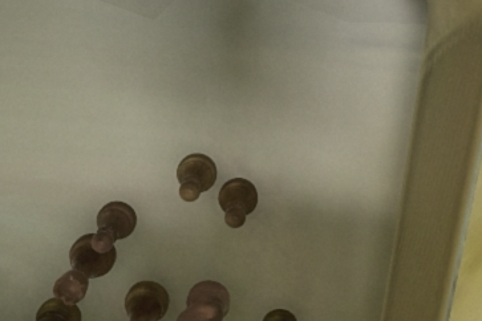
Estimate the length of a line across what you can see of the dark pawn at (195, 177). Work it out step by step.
Physical size ≈ 1.2 cm
Opposite edges: (180, 162), (207, 189)
Size in the image = √((207 - 180)² + (189 - 162)²) = 38 px
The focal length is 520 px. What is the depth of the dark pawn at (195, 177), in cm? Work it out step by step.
Depth = focal length · physical size / size in the image = 520 · 1.2 / 38 = 16.4 cm
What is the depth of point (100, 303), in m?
0.187
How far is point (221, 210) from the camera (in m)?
0.176
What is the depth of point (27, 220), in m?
0.178
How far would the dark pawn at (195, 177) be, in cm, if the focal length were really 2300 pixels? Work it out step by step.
Depth = focal length · physical size / size in the image = 2300 · 1.2 / 38 = 72.6 cm
